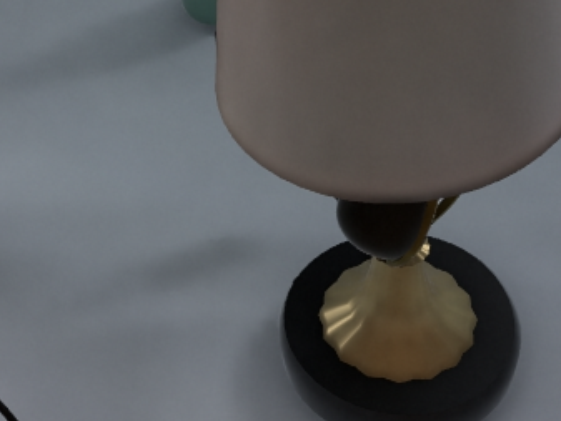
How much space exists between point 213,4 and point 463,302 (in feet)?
1.15

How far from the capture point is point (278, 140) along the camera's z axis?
0.48 metres

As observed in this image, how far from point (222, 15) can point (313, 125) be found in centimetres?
6.3

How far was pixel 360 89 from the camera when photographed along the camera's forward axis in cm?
44.9

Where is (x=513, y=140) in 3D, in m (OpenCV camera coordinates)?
(0.093, -0.028, 0.477)

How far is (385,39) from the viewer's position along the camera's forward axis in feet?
1.42

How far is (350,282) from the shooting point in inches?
26.25

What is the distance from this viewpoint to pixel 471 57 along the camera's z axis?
1.456 ft

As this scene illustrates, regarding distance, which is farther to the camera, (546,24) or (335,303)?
(335,303)

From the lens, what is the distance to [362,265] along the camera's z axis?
26.79 inches

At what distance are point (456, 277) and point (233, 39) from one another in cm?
26.1

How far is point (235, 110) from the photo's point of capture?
1.644 feet

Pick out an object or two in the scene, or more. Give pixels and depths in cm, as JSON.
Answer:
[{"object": "table lamp", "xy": [397, 67], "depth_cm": 44.1}]

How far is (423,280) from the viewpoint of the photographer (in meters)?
0.62

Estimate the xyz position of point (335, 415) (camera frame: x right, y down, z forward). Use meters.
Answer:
(0.030, 0.111, 0.638)

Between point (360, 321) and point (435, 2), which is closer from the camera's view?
point (435, 2)

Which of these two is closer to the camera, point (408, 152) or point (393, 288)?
point (408, 152)

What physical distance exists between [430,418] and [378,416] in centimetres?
2.7
